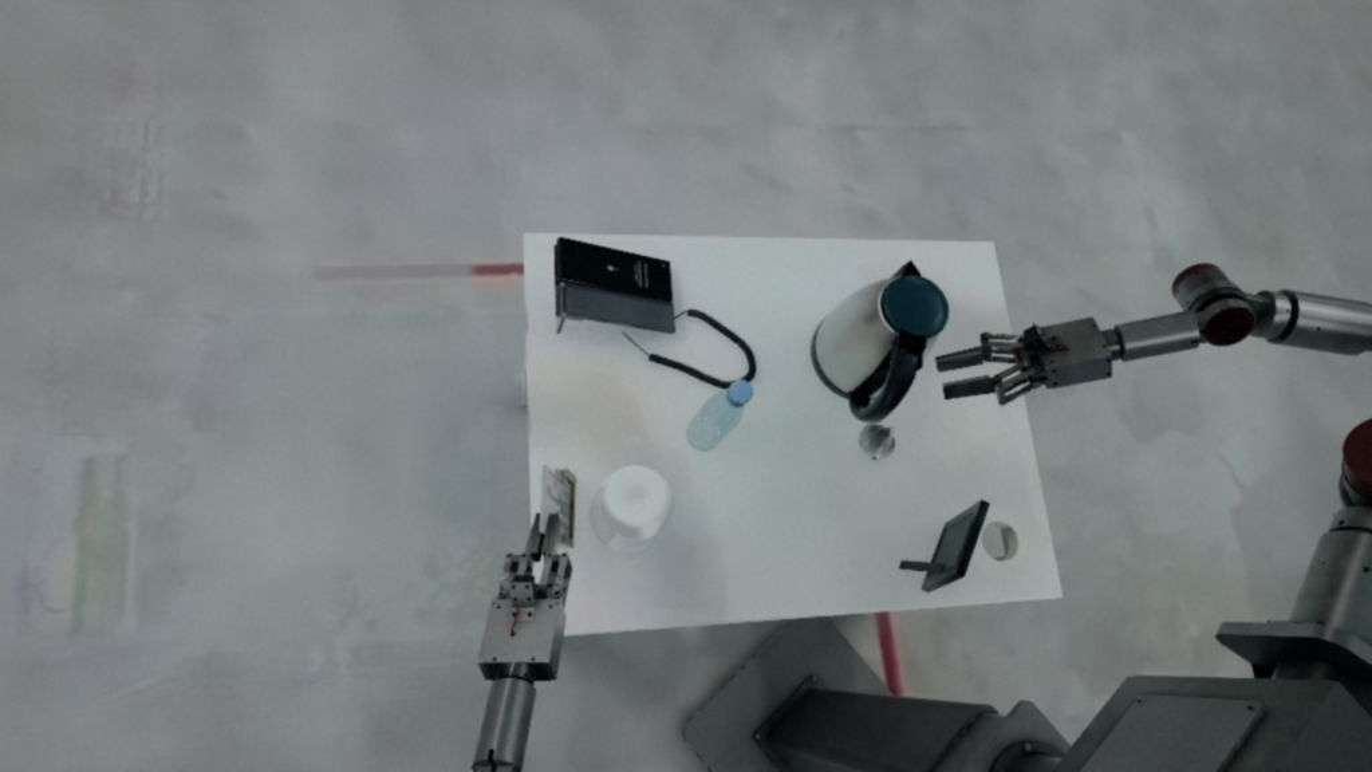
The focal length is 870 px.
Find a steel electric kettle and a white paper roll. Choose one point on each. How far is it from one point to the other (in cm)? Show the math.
Steel electric kettle: at (906, 319), depth: about 118.6 cm
White paper roll: at (622, 497), depth: about 115.4 cm
Offset across the image: about 45.3 cm
Depth offset = 118.6 - 115.4 = 3.2 cm
Total distance = sqrt(offset across the image^2 + depth offset^2) = sqrt(45.3^2 + 3.2^2) = 45.4 cm
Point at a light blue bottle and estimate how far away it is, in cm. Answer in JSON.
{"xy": [706, 424], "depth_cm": 118.3}
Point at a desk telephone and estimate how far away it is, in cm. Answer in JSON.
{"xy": [623, 274], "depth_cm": 129.8}
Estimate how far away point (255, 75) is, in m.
2.171
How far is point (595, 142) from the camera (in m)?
2.305
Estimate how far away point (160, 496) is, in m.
1.846
